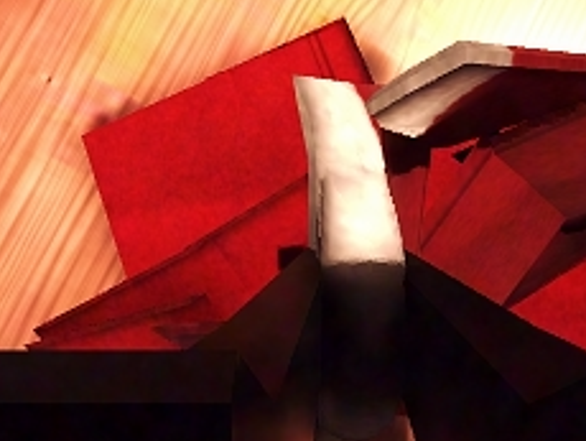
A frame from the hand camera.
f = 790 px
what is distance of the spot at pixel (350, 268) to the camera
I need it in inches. 4.5 inches.
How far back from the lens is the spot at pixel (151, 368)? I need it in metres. 0.055 metres.
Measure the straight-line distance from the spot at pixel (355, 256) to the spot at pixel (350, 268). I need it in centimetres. 0.2 centimetres.
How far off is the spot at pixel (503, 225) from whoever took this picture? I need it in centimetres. 22.2 centimetres.
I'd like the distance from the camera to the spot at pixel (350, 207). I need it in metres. 0.117 metres.
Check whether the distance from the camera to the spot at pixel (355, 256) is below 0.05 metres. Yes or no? No.
